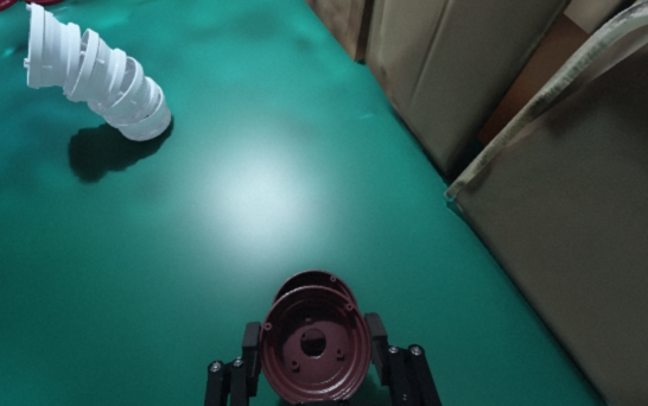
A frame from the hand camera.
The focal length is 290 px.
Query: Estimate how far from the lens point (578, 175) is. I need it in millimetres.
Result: 164 millimetres
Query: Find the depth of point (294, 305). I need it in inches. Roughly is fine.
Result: 7 inches
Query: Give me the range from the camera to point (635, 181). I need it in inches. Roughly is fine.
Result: 6 inches
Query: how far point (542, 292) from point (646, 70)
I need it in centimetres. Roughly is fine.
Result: 15 centimetres
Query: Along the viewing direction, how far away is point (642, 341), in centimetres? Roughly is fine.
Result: 17 centimetres
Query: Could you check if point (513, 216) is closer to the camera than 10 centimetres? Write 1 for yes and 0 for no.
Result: 0
